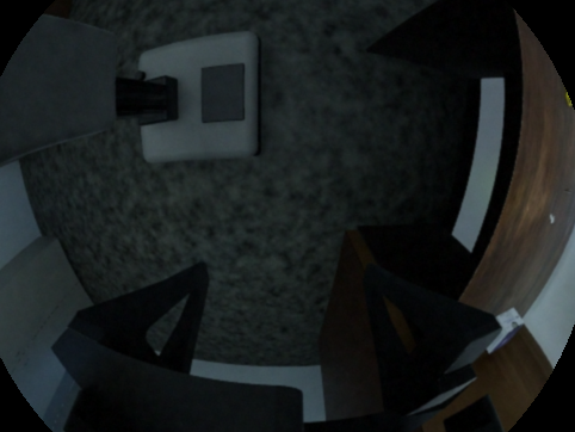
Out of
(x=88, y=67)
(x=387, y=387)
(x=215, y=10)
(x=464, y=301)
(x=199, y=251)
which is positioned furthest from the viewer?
(x=199, y=251)

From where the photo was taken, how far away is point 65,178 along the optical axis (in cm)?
87.7

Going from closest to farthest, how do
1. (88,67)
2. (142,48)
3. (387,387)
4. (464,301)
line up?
(387,387)
(88,67)
(464,301)
(142,48)

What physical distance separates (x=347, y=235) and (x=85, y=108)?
104.1 centimetres

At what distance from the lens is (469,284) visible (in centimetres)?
26.2

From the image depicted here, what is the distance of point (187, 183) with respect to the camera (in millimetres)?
941

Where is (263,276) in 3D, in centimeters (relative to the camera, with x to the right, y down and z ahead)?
(-13.8, 34.2, 118.5)

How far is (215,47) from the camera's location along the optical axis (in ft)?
1.768

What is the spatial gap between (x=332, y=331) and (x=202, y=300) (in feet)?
4.059

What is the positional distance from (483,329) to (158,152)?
894mm

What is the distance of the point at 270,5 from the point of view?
59.7 centimetres

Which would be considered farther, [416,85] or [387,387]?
[416,85]

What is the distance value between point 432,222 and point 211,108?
123.5cm

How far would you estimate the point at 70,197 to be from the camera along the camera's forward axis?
36.94 inches

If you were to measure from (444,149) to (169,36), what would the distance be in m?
1.431

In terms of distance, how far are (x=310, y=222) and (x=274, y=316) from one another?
74.5 cm

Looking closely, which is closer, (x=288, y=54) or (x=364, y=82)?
(x=288, y=54)

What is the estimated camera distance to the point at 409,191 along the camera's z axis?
97.3 centimetres

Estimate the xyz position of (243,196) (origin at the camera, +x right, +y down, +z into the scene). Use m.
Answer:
(-0.200, -0.091, 0.977)

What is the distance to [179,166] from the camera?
904 millimetres

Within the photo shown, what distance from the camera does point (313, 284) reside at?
1.219 metres

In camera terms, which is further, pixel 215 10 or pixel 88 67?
pixel 215 10

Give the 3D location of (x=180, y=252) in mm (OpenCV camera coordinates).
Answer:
(-607, 208, 1114)
